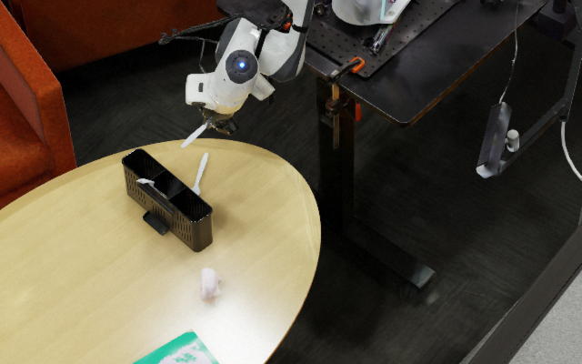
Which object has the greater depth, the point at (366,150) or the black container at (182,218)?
point at (366,150)
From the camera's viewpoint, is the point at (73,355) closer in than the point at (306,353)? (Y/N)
Y
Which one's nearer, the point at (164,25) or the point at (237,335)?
point at (237,335)
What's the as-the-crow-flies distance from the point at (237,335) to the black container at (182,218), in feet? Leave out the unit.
1.0
